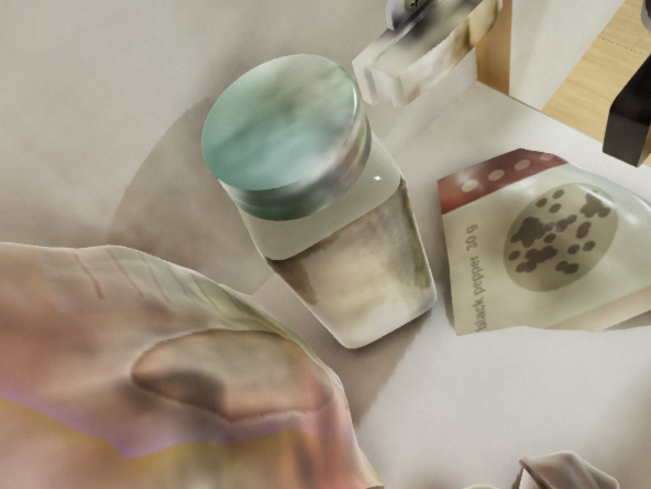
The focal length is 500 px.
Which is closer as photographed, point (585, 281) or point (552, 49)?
point (585, 281)

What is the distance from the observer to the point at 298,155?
0.396 feet

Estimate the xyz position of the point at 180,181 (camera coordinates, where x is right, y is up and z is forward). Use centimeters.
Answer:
(-5.0, 2.2, 17.0)

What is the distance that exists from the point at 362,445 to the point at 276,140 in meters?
0.13

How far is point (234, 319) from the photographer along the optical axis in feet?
0.43

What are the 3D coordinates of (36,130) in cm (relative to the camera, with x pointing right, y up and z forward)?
(-7.7, 3.0, 12.7)

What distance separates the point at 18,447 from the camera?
6.7 cm

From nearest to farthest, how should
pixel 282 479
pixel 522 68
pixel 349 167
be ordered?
pixel 282 479 < pixel 349 167 < pixel 522 68

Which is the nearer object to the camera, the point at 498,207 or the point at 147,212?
the point at 147,212

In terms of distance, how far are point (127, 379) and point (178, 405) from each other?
0.035 feet

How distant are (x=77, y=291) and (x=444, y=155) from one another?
18.8 centimetres

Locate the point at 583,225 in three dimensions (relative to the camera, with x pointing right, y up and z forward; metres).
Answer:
(0.100, 0.007, 0.201)

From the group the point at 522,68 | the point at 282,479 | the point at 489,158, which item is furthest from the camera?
the point at 522,68

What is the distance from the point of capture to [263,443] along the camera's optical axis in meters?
0.11

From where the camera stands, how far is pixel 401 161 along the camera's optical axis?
25.1 cm

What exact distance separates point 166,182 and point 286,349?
2.96 inches

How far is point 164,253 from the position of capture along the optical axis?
185mm

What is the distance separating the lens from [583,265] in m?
0.20

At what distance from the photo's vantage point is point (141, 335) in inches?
3.90

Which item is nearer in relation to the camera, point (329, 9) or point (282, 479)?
point (282, 479)

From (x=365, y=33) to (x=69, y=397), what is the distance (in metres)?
0.16

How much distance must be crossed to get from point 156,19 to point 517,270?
15.8 centimetres

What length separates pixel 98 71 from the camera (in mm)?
130
